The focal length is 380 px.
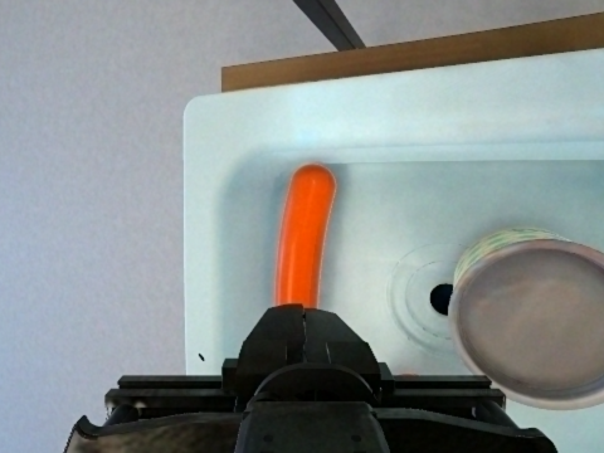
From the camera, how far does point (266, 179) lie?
0.217m

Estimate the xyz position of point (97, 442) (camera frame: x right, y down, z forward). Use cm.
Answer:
(-4.1, 4.3, 7.6)

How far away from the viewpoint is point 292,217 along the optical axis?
207 millimetres

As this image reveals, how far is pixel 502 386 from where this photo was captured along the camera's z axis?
15.0 cm

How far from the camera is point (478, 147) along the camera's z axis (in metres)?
0.157

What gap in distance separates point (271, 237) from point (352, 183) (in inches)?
2.38

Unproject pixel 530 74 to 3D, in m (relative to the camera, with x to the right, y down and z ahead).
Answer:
(0.080, -0.053, 0.135)

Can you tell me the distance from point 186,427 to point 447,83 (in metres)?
0.140

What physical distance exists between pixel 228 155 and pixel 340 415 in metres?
0.137

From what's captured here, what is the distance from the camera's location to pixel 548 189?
0.614 feet

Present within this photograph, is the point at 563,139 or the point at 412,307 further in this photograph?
the point at 412,307

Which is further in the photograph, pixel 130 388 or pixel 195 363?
pixel 195 363

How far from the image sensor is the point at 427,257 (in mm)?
213

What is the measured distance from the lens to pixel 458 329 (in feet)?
0.506

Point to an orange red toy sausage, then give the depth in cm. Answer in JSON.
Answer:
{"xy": [310, 239], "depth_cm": 20.7}

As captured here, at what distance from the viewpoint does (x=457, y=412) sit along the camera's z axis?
9.9 centimetres

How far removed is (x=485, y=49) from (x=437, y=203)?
0.317 feet

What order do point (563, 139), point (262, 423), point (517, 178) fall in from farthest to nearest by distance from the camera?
1. point (517, 178)
2. point (563, 139)
3. point (262, 423)
